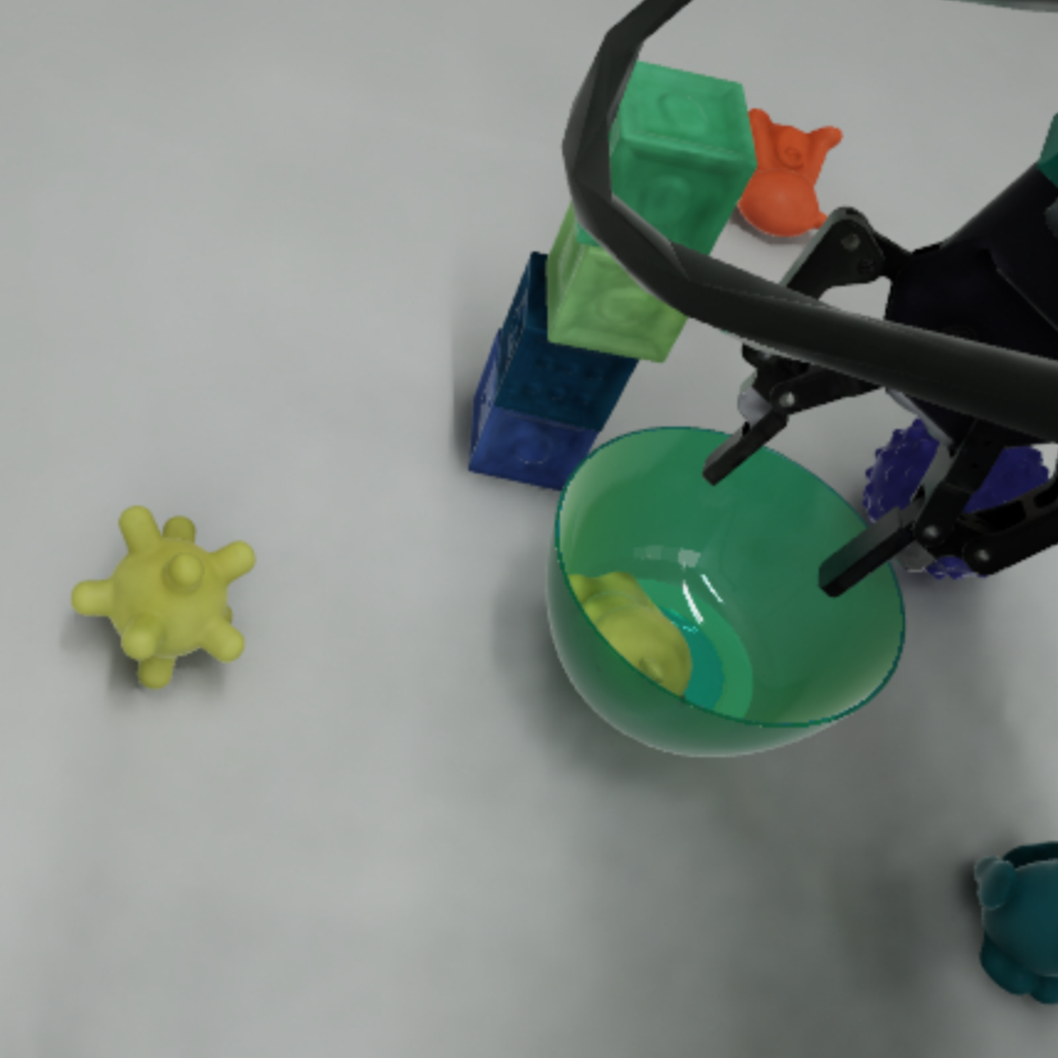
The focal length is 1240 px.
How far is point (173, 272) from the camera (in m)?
0.681
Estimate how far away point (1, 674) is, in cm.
51.5
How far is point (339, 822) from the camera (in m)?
0.502
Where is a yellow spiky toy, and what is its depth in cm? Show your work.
Location: (188, 607)
Endpoints: (138, 667), (195, 530)
Span in the image = sqrt((195 - 138)^2 + (667 - 530)^2) = 148 px
Actual span ≈ 6.2 cm
Depth = focal length * actual span / span in the image = 1240 * 6.2 / 148 = 51.9 cm
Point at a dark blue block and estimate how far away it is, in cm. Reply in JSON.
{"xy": [538, 366], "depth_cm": 56.6}
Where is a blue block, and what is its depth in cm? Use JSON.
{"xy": [524, 462], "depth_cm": 62.2}
